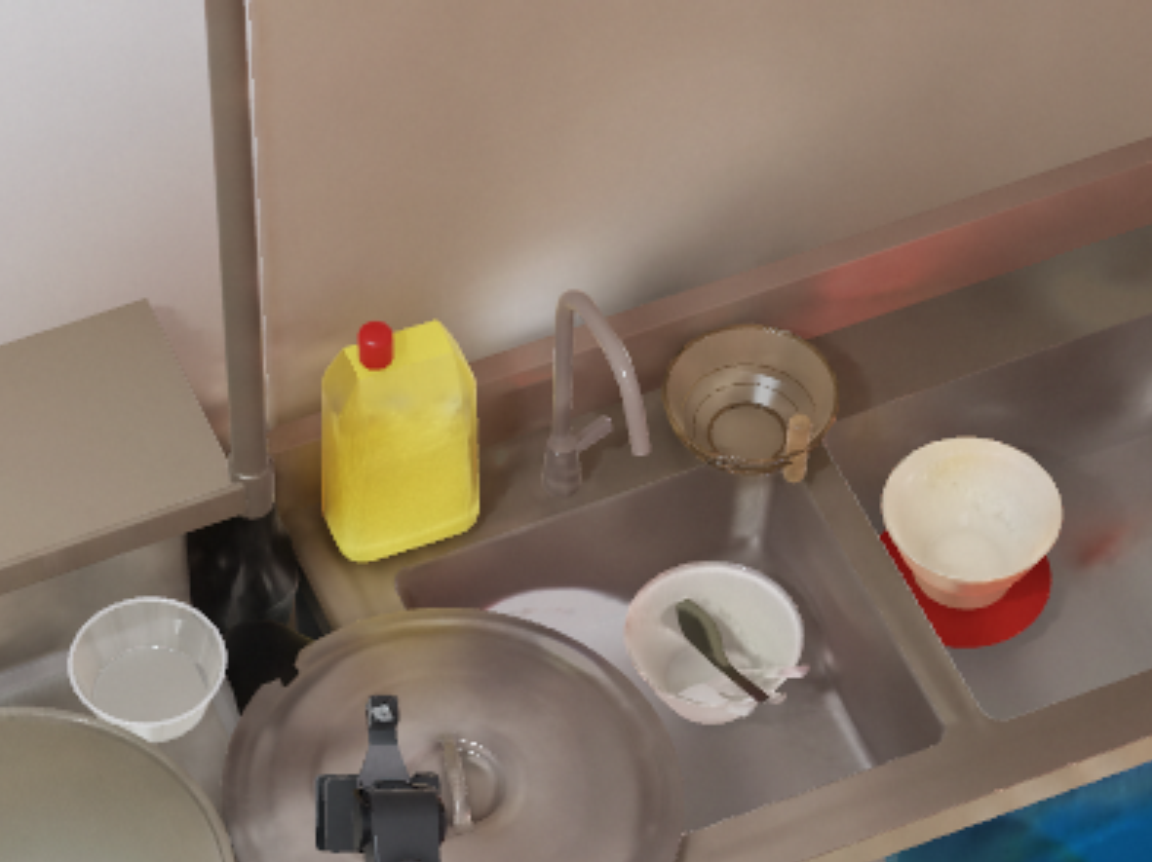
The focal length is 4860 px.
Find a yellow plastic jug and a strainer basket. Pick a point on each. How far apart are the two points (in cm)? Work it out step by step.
Yellow plastic jug: at (369, 404), depth ≈ 450.3 cm
Strainer basket: at (723, 413), depth ≈ 479.0 cm
Offset in the image plane ≈ 34.9 cm
Depth offset = 479.0 − 450.3 = 28.7 cm
Straight-line distance = √(offset in the image plane² + depth offset²) = √(34.9² + 28.7²) = 45.2 cm
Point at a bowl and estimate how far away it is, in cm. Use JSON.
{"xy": [934, 495], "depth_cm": 485.7}
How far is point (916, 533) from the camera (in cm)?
485.1
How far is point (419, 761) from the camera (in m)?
4.521
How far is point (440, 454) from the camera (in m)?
4.585
